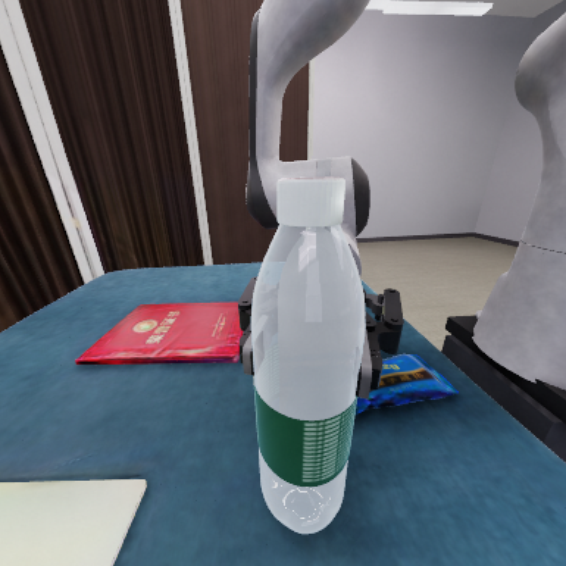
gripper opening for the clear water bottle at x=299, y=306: 6 cm
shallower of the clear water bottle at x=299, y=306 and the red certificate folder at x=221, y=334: the clear water bottle
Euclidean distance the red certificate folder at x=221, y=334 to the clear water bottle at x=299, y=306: 29 cm
